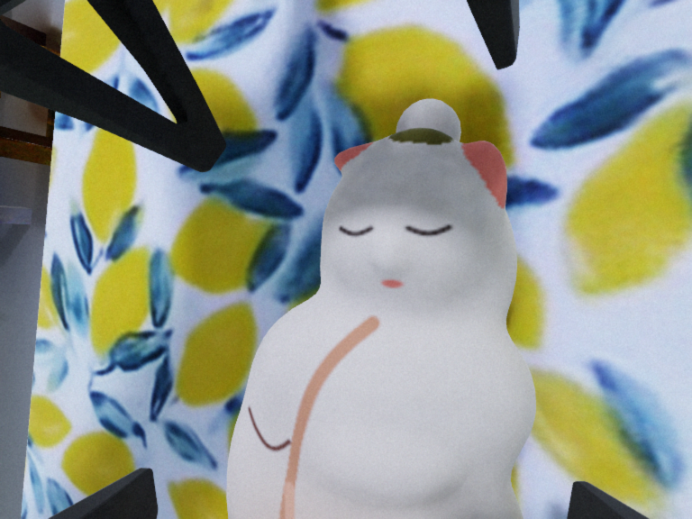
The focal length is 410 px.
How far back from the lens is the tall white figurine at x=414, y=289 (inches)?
4.1 inches
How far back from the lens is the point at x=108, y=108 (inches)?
4.3 inches
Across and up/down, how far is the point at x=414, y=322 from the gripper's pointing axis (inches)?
0.5 inches right, 1.5 inches up
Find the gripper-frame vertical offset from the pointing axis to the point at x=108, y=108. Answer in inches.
3.6 inches up
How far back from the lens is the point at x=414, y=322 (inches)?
4.2 inches
